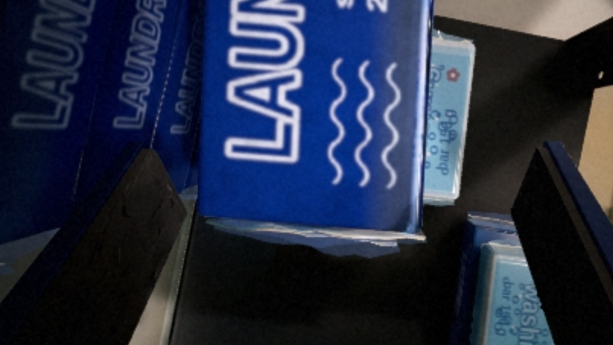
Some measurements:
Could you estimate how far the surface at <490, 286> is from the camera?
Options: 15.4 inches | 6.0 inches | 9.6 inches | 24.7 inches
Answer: 9.6 inches
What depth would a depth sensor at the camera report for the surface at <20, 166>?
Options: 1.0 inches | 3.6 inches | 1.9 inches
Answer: 3.6 inches
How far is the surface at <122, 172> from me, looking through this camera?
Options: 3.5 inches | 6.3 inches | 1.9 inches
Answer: 3.5 inches
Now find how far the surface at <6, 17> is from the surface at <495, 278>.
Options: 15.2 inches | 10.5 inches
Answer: 10.5 inches
